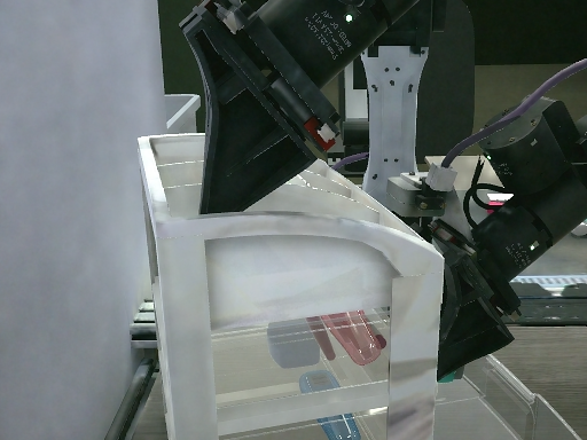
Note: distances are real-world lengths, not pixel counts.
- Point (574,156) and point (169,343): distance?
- 40.3cm
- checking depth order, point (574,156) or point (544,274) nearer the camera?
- Point (574,156)
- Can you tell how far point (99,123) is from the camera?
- 71.9cm
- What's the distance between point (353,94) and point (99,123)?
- 82.6cm
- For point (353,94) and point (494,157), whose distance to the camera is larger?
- Point (353,94)
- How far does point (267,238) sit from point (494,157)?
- 26.9cm
